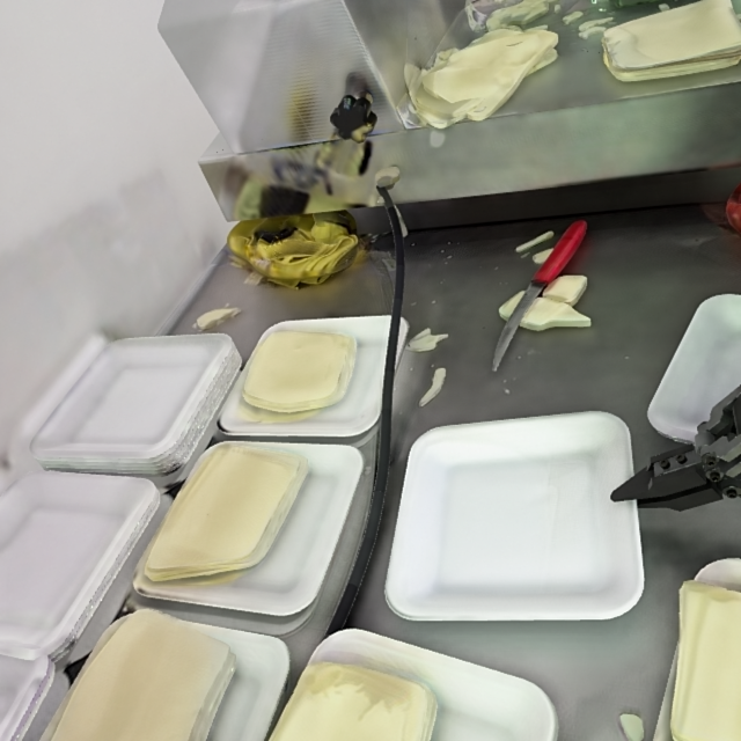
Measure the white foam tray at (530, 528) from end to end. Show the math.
Real size ≈ 15.0 cm
Edge pixels: (398, 517), (637, 514)
Apparent size = √((637 − 398)² + (517 − 514)²) = 239 px
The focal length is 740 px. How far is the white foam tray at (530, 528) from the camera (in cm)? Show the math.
Depth = focal length × real size ÷ apparent size = 740 × 15.0 ÷ 239 = 46.4 cm
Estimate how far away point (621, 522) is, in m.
0.438
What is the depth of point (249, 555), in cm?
50.9
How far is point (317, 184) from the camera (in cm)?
74.6
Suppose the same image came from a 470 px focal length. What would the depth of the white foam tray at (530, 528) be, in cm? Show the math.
Depth = focal length × real size ÷ apparent size = 470 × 15.0 ÷ 239 = 29.5 cm
